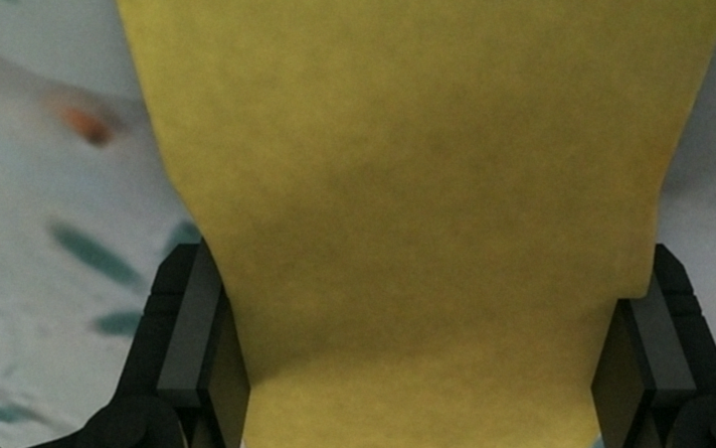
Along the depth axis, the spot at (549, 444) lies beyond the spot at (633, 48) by 5.3 cm.
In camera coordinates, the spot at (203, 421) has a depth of 9.7 cm.
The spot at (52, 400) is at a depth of 18.7 cm.
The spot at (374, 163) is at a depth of 8.6 cm.
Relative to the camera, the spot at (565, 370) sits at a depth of 11.3 cm.
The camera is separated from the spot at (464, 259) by 9.7 cm.
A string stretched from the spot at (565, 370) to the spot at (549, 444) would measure 2.2 cm.
